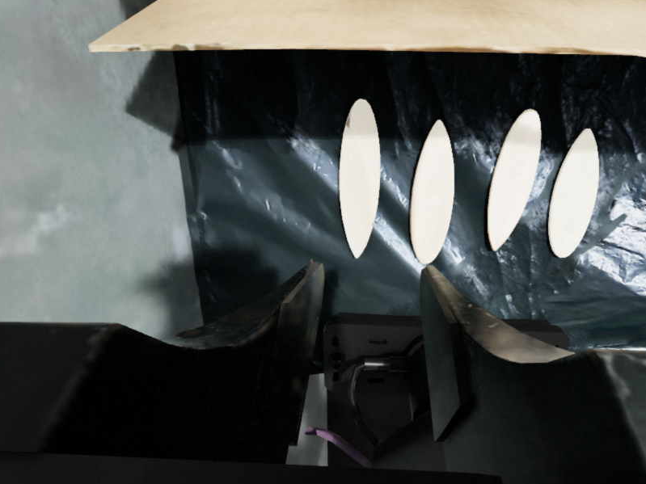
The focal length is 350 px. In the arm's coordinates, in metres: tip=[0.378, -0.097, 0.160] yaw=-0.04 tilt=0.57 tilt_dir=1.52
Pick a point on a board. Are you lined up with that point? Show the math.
Board: at (525, 140)
Spot straight below the gripper: (372, 196)
Gap right in the image: about 0.105 m
Gap up in the image: about 0.043 m
Image right, in the arm's axes = (cos(yaw), sin(yaw)) = (cos(-0.04), sin(-0.04)) = (0.999, -0.040)
Image up, in the arm's axes = (-sin(yaw), cos(yaw)) = (0.040, 0.999)
Move = gap right * image right + gap up * image up = 0.105 * (0.999, -0.040) + 0.043 * (0.040, 0.999) = (0.107, 0.039) m
Goal = tip + move = (0.378, -0.097) + (0.107, 0.039) = (0.485, -0.058) m
Length of the move = sqrt(0.107^2 + 0.039^2) = 0.114 m
Lined up (within 0.02 m)? 0.114 >= 0.02, so no
